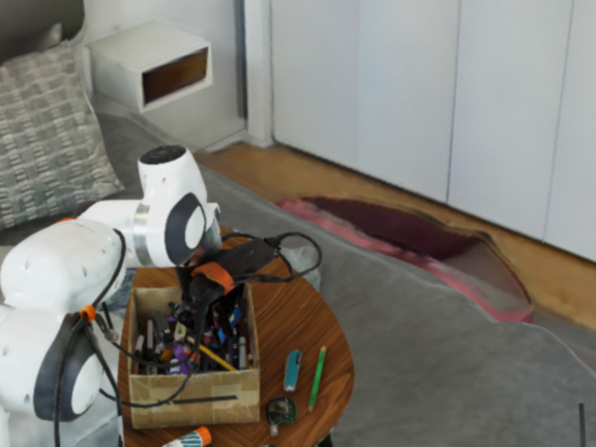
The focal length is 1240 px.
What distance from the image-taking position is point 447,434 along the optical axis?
2640mm

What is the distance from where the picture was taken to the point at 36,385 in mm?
1321

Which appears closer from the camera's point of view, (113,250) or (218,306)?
(113,250)

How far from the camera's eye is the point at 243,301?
2.100 meters

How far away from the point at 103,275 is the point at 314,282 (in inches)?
61.74

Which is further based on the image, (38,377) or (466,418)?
(466,418)

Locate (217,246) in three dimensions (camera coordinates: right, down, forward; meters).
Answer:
(-0.118, 0.034, 1.831)

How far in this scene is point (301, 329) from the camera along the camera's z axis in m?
2.156

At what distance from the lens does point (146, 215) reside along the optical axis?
5.545ft

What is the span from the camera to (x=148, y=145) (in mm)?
3675

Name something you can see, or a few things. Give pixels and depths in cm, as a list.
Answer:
- pocket knife (295, 364): 204.4 cm
- correction tape (274, 406): 195.8 cm

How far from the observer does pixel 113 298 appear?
2924 mm

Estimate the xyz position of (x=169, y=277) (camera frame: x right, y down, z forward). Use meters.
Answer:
(-0.237, 0.100, 2.281)

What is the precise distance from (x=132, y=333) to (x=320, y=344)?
0.330 metres

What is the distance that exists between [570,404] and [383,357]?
422 mm

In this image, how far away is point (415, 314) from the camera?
2.946 metres

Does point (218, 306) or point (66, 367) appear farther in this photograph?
point (218, 306)

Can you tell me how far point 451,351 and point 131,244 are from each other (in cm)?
130.6
